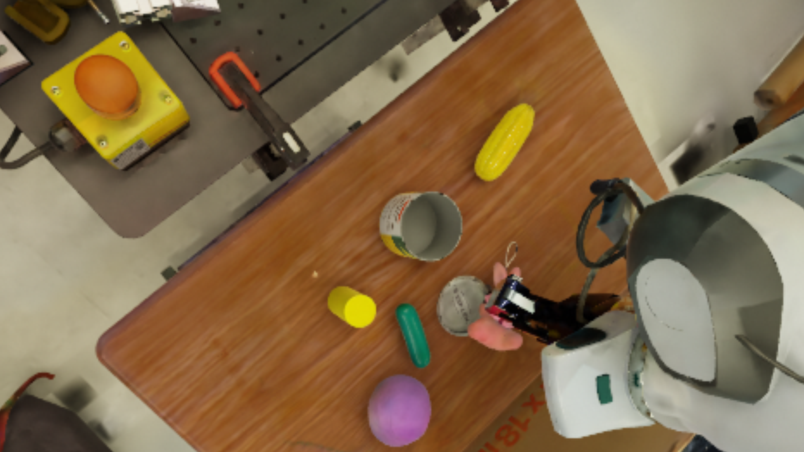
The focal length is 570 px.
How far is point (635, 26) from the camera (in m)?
1.573
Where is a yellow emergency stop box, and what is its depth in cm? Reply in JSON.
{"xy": [109, 87], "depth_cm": 38.2}
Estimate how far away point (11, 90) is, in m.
0.447
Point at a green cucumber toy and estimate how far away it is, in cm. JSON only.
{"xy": [408, 325], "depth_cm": 57.5}
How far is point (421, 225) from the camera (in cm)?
58.6
